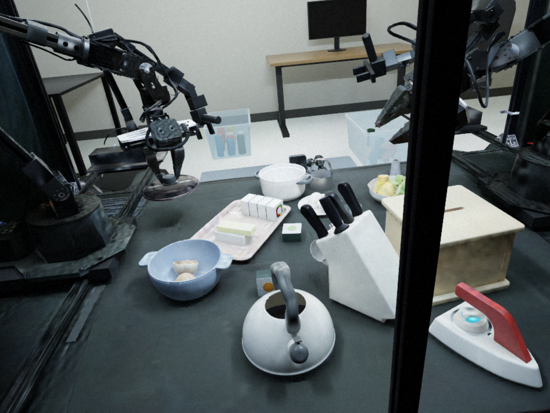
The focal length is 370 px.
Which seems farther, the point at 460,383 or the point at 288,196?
the point at 288,196

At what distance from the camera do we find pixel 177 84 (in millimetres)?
1127

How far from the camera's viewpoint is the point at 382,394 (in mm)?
435

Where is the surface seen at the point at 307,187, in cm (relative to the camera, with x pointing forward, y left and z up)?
(95.1, -8.4, 5.0)

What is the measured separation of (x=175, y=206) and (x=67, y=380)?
0.481 metres

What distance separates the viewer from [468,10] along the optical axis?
0.187 meters

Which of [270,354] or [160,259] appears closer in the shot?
[270,354]

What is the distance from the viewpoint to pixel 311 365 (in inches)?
18.04

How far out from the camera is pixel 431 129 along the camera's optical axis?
0.214 metres

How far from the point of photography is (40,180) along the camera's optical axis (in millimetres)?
612

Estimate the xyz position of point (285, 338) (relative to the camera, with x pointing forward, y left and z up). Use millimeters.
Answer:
(450, -12, -158)

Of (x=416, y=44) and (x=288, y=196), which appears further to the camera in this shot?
(x=288, y=196)

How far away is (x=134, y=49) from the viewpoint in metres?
1.048

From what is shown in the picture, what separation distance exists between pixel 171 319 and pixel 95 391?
0.136 meters

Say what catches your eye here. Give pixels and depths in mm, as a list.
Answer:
- black knife handle [343,189]: 547 mm
- yellow block [223,227]: 736 mm
- white knife block [369,278]: 506 mm
- white pot [285,176]: 962 mm
- light blue container [155,261]: 637 mm
- white kettle [285,341]: 449 mm

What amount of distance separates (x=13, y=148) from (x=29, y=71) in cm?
36.7

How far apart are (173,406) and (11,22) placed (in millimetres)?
574

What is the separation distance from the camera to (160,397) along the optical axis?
0.458 metres
